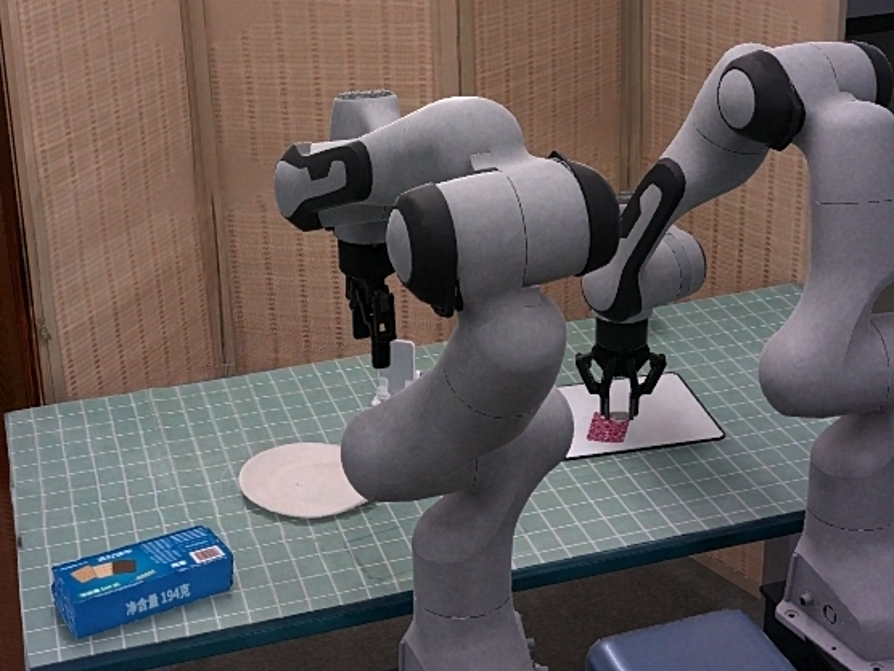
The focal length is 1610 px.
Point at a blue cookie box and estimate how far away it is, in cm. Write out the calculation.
Position in the image: (163, 580)
Edge pixels: (55, 606), (231, 551)
Apparent size = √((231 - 55)² + (606 - 551)²) = 184 px
Physical size ≈ 22.7 cm
Distance from the camera = focal length · physical size / apparent size = 1610 · 22.7 / 184 = 198.6 cm
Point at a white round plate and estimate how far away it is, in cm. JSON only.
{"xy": [303, 483], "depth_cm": 229.3}
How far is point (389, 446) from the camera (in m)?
1.65
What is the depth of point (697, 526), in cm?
217.2
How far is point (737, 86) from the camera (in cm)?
182.8
